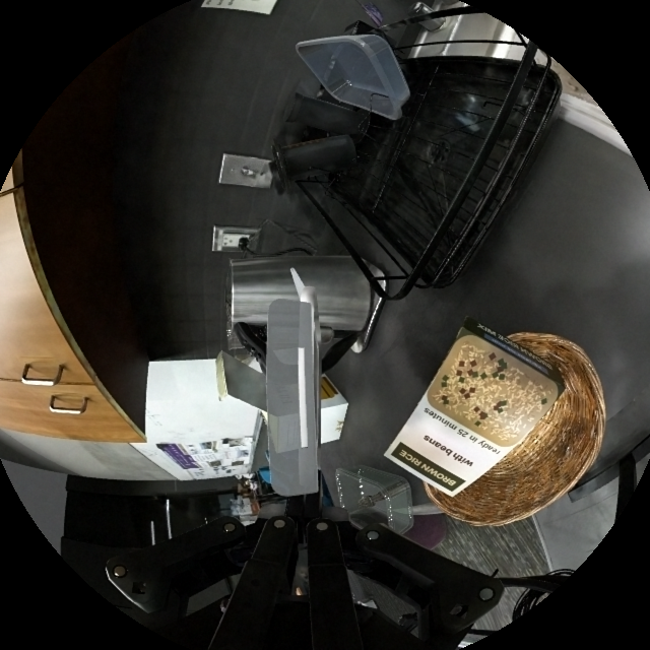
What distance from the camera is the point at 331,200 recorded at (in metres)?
0.522

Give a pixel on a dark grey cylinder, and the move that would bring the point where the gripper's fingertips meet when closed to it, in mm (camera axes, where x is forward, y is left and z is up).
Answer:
(296,158), offset (192, 35, 339)

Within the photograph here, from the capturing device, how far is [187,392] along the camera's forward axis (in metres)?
1.160

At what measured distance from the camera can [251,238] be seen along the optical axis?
20.60 inches

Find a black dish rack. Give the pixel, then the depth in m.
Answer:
[420, 268], 0.169 m

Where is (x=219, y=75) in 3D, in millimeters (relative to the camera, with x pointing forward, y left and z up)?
(234, 187, 443)

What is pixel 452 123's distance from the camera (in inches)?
8.05

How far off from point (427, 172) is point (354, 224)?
0.207 m

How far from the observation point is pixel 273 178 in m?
0.438

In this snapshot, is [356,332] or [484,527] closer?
[356,332]

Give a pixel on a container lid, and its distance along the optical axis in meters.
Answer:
[299, 419], 0.096 meters

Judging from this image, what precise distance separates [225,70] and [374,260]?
0.464 meters

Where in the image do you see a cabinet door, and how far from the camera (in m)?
[73,403], 0.289 m

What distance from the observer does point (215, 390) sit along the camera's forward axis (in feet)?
4.043

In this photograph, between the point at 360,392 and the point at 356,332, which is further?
the point at 360,392

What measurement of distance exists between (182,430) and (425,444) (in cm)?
188.1

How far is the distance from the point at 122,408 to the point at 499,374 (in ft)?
2.177

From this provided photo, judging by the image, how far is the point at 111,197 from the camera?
0.306m

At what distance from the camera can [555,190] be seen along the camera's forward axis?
13.1cm

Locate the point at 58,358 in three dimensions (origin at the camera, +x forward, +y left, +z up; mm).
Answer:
(213, 426, -53)

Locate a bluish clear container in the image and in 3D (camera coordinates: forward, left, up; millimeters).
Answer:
(358, 68), at (227, -53, 410)

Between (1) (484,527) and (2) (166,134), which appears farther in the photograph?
(1) (484,527)
